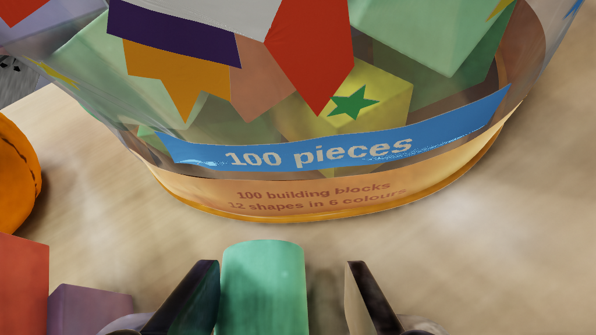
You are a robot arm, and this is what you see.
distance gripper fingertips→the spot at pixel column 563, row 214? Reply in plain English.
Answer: The spot at pixel column 563, row 214 is located 12.2 cm from the end effector's fingertips.
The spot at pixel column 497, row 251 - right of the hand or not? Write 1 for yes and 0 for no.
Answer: 1
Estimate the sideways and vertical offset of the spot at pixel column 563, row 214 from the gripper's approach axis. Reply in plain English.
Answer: Aligning the claw with the spot at pixel column 563, row 214 in the gripper's frame takes 11.9 cm to the right and 2.1 cm up.
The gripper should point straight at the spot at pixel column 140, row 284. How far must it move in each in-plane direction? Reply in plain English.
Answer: To point right at the spot at pixel column 140, row 284, I need to shift 7.9 cm to the left and 2.5 cm down.
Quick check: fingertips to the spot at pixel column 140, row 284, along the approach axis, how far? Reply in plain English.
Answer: Measured along the approach axis, the fingertips are short of the spot at pixel column 140, row 284 by 3.8 cm.
